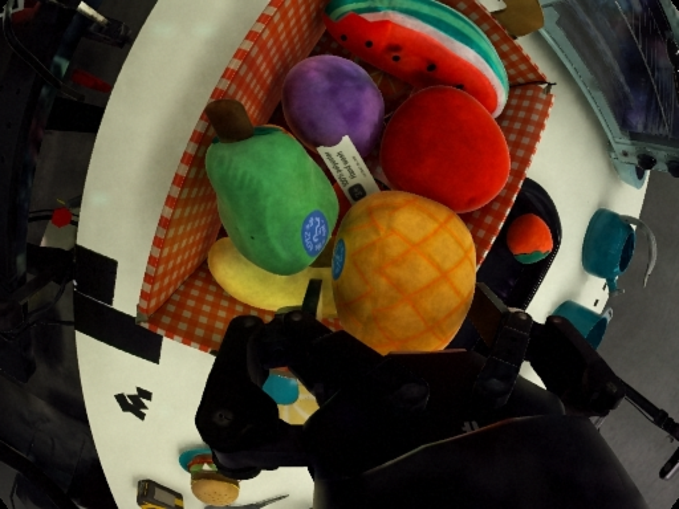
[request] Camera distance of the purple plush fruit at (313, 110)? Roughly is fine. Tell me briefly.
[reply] About 14 cm from the camera.
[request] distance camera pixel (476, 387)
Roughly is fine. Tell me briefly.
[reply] About 7 cm.
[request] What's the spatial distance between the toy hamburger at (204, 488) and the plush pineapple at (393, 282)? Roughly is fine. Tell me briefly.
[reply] Looks like 36 cm.
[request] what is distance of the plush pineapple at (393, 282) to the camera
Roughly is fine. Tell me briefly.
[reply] Estimated at 13 cm.
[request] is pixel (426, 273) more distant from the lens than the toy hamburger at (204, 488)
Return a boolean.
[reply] false
